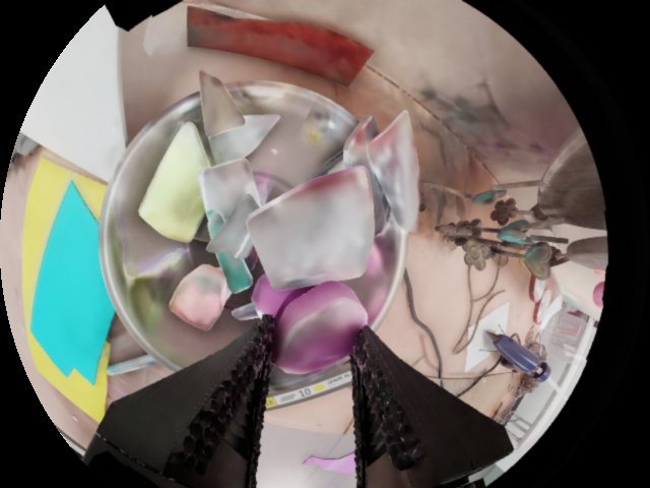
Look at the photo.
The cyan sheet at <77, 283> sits 0.101 m from the camera.
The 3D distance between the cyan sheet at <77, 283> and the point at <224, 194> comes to 0.169 m.
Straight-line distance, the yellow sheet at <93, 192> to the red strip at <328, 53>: 0.209 m.
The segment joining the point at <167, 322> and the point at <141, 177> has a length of 0.083 m.
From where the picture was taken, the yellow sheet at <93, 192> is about 0.105 m away.
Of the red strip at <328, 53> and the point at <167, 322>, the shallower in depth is the point at <167, 322>.
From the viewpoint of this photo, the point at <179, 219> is 0.099 m away.
